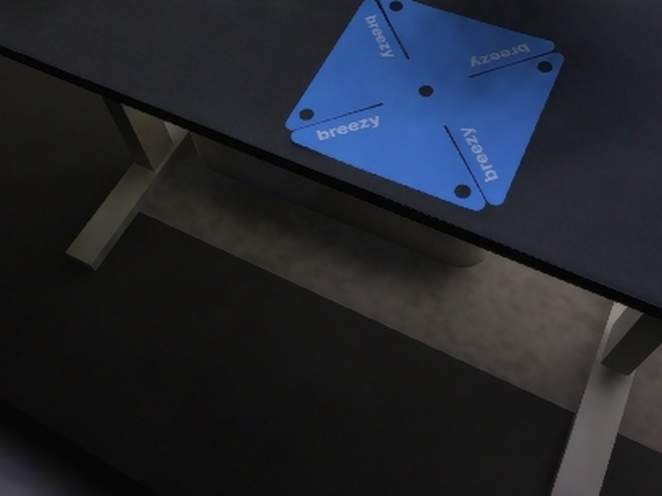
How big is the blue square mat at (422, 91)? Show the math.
Physical size ≈ 20.9 cm
Endpoints: (327, 56), (531, 133)
Apparent size = sqrt((531 - 327)^2 + (133 - 56)^2) = 218 px
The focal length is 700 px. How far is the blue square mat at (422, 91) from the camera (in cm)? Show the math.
Distance from the camera = focal length * physical size / apparent size = 700 * 20.9 / 218 = 67.1 cm
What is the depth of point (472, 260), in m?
1.39
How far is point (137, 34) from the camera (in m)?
0.74
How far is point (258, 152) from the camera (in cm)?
65.8
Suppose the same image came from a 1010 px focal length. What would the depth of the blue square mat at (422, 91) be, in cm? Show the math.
Distance from the camera = focal length * physical size / apparent size = 1010 * 20.9 / 218 = 96.8 cm
